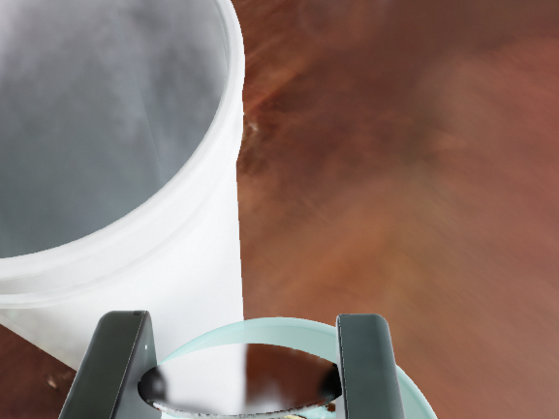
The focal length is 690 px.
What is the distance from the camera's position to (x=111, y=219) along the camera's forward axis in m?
0.277

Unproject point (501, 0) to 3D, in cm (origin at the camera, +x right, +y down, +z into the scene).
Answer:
(13.3, -12.6, 40.7)

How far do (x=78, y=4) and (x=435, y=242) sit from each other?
0.215 metres

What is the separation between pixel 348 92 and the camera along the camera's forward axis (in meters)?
0.379

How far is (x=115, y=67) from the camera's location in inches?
8.02

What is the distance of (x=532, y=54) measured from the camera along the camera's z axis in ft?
1.276

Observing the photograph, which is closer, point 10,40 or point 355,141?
point 10,40

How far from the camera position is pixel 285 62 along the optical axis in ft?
1.276

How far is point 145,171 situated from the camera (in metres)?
0.253

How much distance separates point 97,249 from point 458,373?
22.9 cm

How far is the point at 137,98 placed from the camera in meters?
0.215

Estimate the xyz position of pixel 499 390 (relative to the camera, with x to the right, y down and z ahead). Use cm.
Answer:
(9.9, 8.2, 30.6)

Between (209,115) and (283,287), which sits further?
(283,287)

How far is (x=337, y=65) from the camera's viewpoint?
15.25 inches

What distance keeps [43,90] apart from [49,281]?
93 mm

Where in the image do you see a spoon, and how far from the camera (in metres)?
(221, 383), 0.078 metres

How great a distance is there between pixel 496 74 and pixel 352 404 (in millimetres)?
340

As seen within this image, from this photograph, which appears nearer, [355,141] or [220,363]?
[220,363]
